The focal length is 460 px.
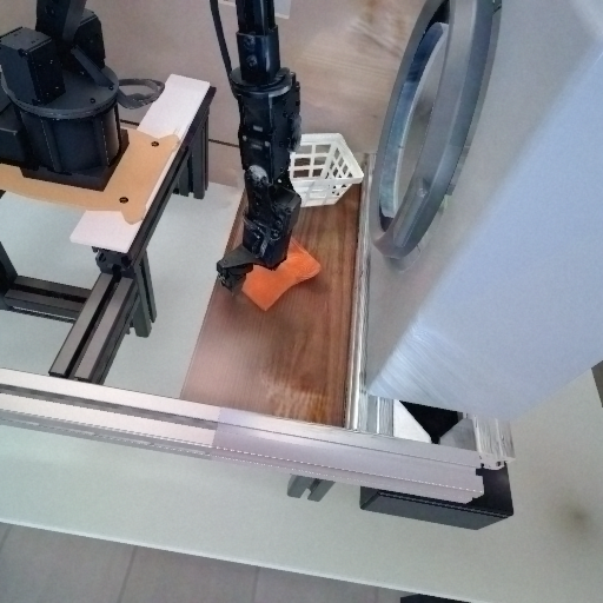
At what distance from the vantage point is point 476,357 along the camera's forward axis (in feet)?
1.229

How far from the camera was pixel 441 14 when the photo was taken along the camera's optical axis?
42.4cm

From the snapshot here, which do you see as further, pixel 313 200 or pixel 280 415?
pixel 313 200

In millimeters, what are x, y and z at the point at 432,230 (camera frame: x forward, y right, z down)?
(520, 150, -81)

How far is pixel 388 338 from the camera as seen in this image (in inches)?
16.07

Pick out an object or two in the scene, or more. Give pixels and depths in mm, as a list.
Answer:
- white basket (319, 194): 676 mm
- washing machine door (422, 186): 327 mm

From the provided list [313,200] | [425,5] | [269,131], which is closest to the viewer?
[269,131]

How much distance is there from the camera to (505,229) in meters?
0.264

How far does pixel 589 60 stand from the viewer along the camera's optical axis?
7.45 inches

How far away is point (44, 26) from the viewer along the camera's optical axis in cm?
38.1

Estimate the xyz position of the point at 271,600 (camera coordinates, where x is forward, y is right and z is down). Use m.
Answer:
(1.101, -0.073, 0.722)

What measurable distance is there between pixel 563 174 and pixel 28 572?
4.335ft

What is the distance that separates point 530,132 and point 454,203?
0.290 ft

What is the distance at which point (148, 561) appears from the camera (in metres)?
1.107

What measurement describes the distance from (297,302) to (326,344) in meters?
0.066

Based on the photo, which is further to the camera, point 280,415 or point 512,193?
point 280,415

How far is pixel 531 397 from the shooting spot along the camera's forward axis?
416 millimetres

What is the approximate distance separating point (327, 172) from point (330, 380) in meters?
0.360
